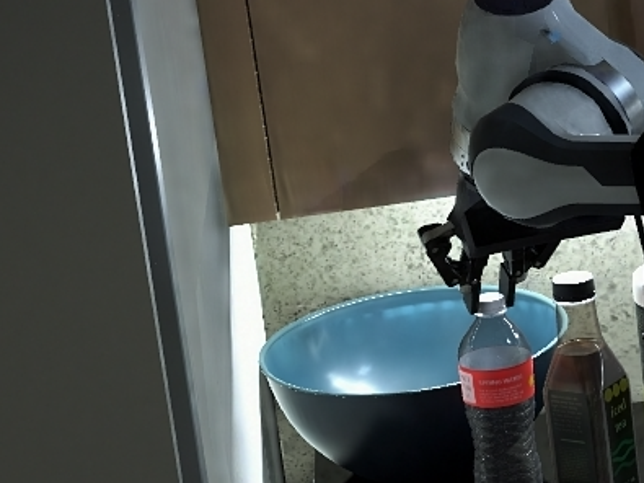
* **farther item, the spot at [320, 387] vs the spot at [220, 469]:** The spot at [320, 387].
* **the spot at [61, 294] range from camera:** 2.12 meters.
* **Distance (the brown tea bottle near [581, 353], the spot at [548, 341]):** 0.22 meters.
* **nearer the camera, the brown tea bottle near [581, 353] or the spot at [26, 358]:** The spot at [26, 358].
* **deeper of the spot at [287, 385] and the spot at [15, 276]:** The spot at [287, 385].
